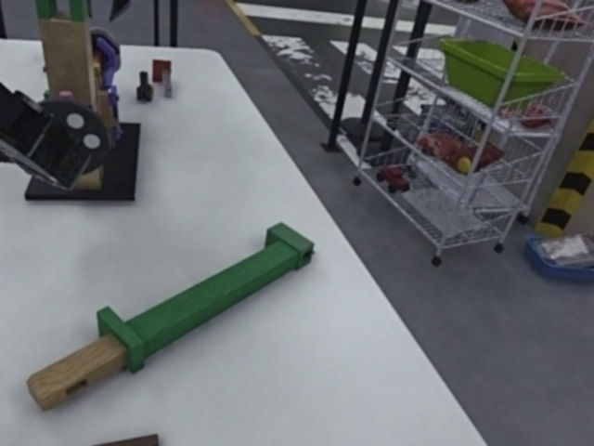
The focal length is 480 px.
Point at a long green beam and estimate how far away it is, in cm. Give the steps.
Location: (168, 323)
Endpoints: (27, 386), (314, 242)
Size in pixels = sqrt((314 - 27)^2 + (386 - 242)^2) = 321 px
Physical size ≈ 31.1 cm
Distance from the camera = focal length * physical size / size in pixels = 480 * 31.1 / 321 = 46.5 cm
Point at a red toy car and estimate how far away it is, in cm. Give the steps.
Location: (393, 176)
Endpoints: (381, 168), (405, 192)
Size in pixels = sqrt((405 - 381)^2 + (192 - 168)^2) = 34 px
Physical size ≈ 15.5 cm
Distance from the camera = focal length * physical size / size in pixels = 480 * 15.5 / 34 = 218.8 cm
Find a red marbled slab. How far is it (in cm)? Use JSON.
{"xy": [440, 149], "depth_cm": 183.2}
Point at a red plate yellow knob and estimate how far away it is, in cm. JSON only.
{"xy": [158, 67], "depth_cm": 97.1}
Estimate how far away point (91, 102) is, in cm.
55.4
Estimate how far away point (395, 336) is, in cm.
50.1
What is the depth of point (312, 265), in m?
0.578
